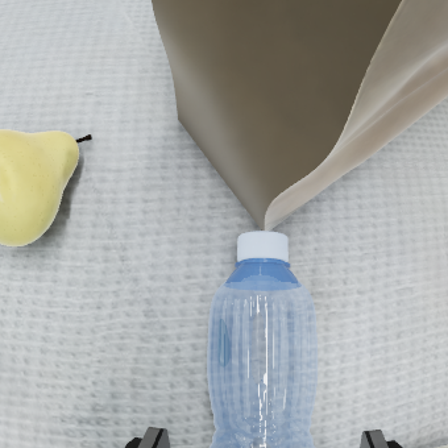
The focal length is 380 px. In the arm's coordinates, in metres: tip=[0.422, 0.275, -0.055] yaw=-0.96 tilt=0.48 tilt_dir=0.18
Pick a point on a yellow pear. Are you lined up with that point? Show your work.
Yellow pear: at (11, 171)
Where the gripper would land: (249, 424)
Offset right in the image ~ -0.135 m
Offset up in the image ~ 0.119 m
Image right, in the arm's axes = (cos(yaw), sin(yaw)) = (cos(-0.96), sin(-0.96)) = (0.574, -0.819)
Image up, in the arm's axes = (-sin(yaw), cos(yaw)) = (0.819, 0.574)
Move = offset right * image right + offset up * image up = -0.135 * (0.574, -0.819) + 0.119 * (0.819, 0.574) = (0.020, 0.179) m
New position = tip + move = (0.422, 0.275) + (0.020, 0.179) = (0.442, 0.454) m
Length of the move = sqrt(0.020**2 + 0.179**2) = 0.180 m
Lined up (within 0.02 m)? 0.180 >= 0.02, so no
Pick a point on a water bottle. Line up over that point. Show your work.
Water bottle: at (264, 382)
Where the gripper would land: (249, 424)
Offset right in the image ~ 0.006 m
Offset up in the image ~ 0.023 m
Image right, in the arm's axes = (cos(yaw), sin(yaw)) = (cos(-0.96), sin(-0.96)) = (0.574, -0.819)
Image up, in the arm's axes = (-sin(yaw), cos(yaw)) = (0.819, 0.574)
Move = offset right * image right + offset up * image up = 0.006 * (0.574, -0.819) + 0.023 * (0.819, 0.574) = (0.022, 0.008) m
New position = tip + move = (0.422, 0.275) + (0.022, 0.008) = (0.444, 0.283) m
Length of the move = sqrt(0.022**2 + 0.008**2) = 0.023 m
Lined up already (within 0.02 m)? 0.023 >= 0.02, so no
